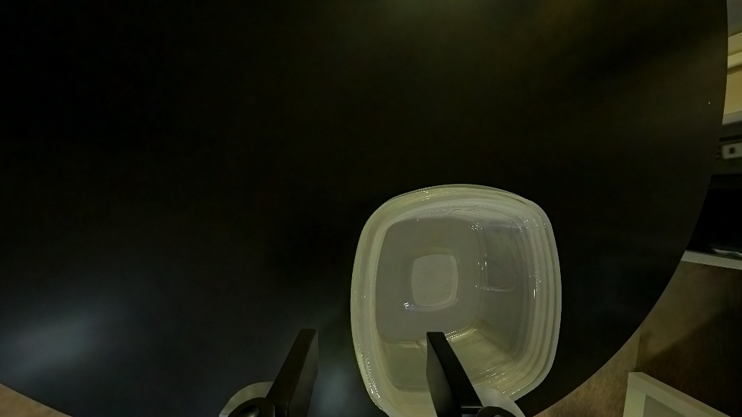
What depth would a depth sensor at the camera report for the spot at pixel column 506, row 187 in cm? Digits only.
25.3
Is the clear lunchbox near column 506, row 231 less than 7.2 centimeters from the gripper's fingertips? (Y/N)
N.
40 centimeters forward along the gripper axis — would that still leave it short of the spot at pixel column 576, row 278? (Y/N)
N.
Do we move right or left to line up with the spot at pixel column 506, row 187?
right
